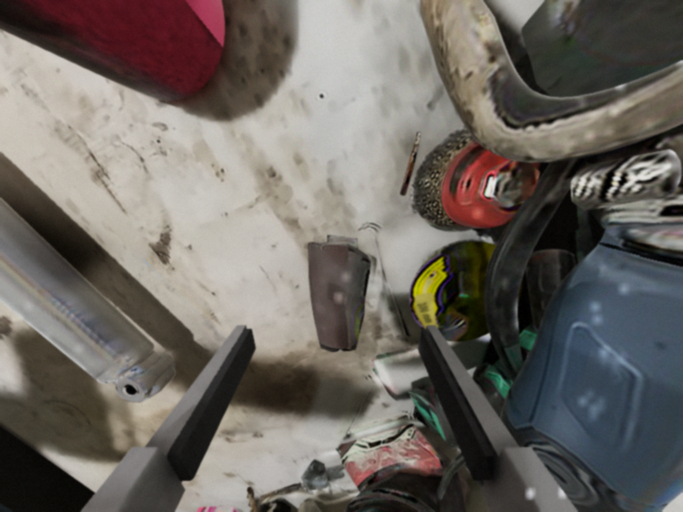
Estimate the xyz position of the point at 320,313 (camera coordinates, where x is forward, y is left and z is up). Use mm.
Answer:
(191, 19, -53)

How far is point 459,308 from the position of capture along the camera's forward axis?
176 mm

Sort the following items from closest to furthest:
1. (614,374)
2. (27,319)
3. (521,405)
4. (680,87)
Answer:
(680,87)
(614,374)
(521,405)
(27,319)

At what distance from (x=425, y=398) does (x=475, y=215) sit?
6.71 inches

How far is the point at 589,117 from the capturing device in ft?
0.231

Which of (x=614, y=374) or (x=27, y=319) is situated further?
(x=27, y=319)

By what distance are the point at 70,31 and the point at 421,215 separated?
20.8 centimetres

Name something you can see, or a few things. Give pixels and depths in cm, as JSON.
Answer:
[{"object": "brown sanding block", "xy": [333, 308], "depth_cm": 18.2}, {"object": "silver metal tube", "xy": [68, 300], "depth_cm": 14.9}]

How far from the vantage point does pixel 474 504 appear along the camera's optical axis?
10.23 inches

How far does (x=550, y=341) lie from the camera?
0.105m

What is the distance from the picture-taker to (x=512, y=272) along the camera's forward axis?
4.76 inches

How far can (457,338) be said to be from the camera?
0.185 metres

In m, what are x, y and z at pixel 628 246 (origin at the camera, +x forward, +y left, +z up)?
(0.087, -0.121, 0.004)

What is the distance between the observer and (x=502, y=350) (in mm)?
142

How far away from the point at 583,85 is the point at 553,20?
0.041m

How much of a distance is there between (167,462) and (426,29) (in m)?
0.205

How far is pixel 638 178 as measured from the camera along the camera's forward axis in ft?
0.277

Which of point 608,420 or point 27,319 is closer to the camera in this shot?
point 608,420
